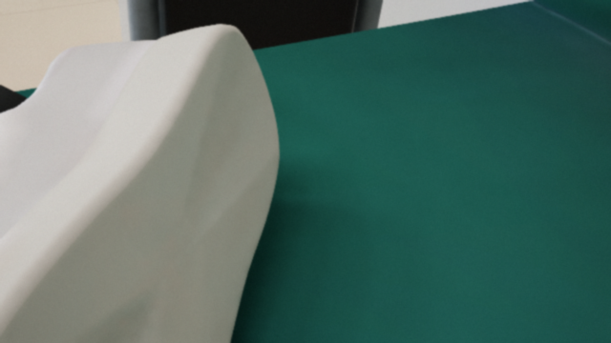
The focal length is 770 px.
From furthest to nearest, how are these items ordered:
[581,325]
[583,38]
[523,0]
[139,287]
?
1. [523,0]
2. [583,38]
3. [581,325]
4. [139,287]

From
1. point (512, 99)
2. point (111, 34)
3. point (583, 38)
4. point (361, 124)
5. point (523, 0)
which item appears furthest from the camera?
point (111, 34)

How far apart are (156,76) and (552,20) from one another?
36.0cm

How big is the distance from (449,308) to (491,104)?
0.168m

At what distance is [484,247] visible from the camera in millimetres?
322

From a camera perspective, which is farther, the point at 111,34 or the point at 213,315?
the point at 111,34

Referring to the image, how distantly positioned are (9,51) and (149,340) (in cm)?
207.1

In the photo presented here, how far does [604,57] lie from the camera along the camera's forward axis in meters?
0.481

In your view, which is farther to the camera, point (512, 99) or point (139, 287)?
point (512, 99)

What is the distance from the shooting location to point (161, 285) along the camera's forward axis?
0.702 feet

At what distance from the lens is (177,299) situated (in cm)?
22.0

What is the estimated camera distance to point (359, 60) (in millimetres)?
465

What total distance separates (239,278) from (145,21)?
36.4cm

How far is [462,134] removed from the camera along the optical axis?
0.397m

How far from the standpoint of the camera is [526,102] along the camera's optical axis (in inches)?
16.88

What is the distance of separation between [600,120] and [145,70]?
26.5 centimetres

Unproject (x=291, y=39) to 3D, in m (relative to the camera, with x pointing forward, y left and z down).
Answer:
(0.615, 0.011, -0.106)

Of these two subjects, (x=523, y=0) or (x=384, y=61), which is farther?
(x=523, y=0)

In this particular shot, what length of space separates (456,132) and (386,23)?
137.6 cm

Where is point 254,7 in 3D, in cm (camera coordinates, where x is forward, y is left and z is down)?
(58.3, 3.9, -12.5)

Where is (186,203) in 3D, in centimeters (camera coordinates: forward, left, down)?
(23.3, 3.6, 1.0)

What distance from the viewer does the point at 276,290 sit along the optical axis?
29.6 centimetres

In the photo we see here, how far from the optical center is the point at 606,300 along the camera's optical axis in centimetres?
29.8
